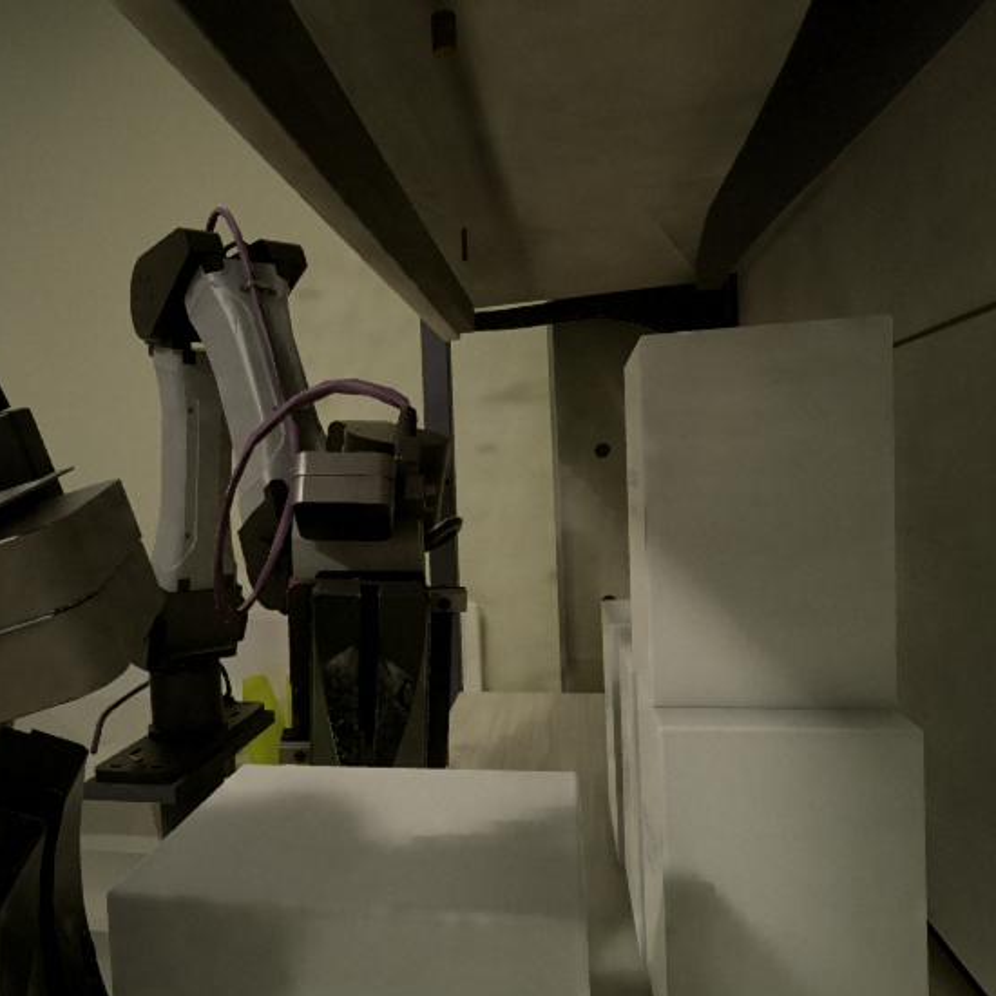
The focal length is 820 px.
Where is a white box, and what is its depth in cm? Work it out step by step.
Pixel: (714, 603)
Edges: (758, 326), (763, 707)
Apparent size = √((763 − 758)² + (707 − 326)²) = 381 px
True size ≈ 14.7 cm
Distance from the camera = focal length × true size / apparent size = 820 × 14.7 / 381 = 31.6 cm
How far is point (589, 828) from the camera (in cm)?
55.1
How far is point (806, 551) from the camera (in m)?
0.31
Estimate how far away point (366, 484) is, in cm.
32.9
